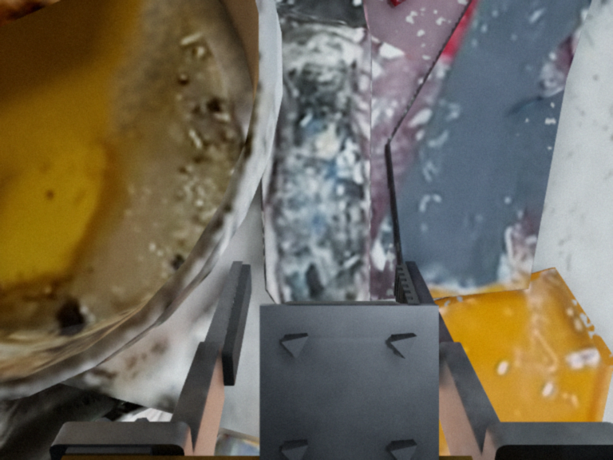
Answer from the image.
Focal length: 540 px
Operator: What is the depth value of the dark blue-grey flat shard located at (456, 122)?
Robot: 22.0cm
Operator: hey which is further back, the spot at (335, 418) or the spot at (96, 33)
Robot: the spot at (96, 33)
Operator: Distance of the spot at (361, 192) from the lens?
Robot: 20.0cm
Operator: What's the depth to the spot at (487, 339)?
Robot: 21.7cm
